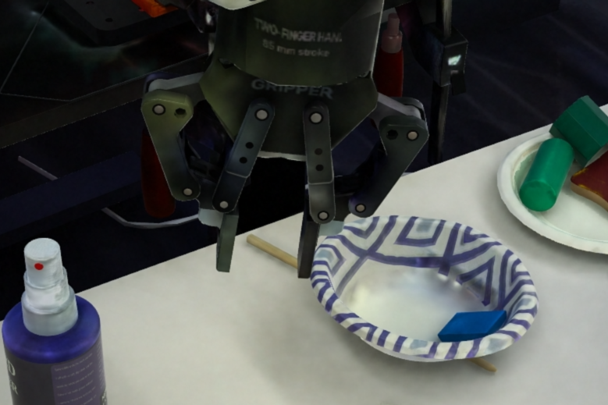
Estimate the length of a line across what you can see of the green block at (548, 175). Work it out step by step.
Real size ≈ 2.7 cm
Endpoints: (530, 167), (563, 182)
Size in pixels = √((563 - 530)² + (182 - 167)²) = 36 px
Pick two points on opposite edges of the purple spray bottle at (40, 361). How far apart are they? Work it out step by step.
Real size ≈ 5.0 cm
Endpoints: (7, 365), (102, 356)
Size in pixels = √((102 - 7)² + (365 - 356)²) = 95 px
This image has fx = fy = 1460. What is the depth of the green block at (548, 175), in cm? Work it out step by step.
Distance = focal length × real size / size in pixels = 1460 × 2.7 / 36 = 109.5 cm
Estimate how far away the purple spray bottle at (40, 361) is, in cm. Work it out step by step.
Distance = focal length × real size / size in pixels = 1460 × 5.0 / 95 = 76.8 cm
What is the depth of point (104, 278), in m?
2.125
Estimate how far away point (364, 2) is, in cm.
63.9
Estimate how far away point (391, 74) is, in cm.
116.8
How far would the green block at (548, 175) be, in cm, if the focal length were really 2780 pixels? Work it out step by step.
Distance = focal length × real size / size in pixels = 2780 × 2.7 / 36 = 208.5 cm
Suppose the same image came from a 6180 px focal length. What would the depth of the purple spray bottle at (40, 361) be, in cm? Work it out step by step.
Distance = focal length × real size / size in pixels = 6180 × 5.0 / 95 = 325.3 cm
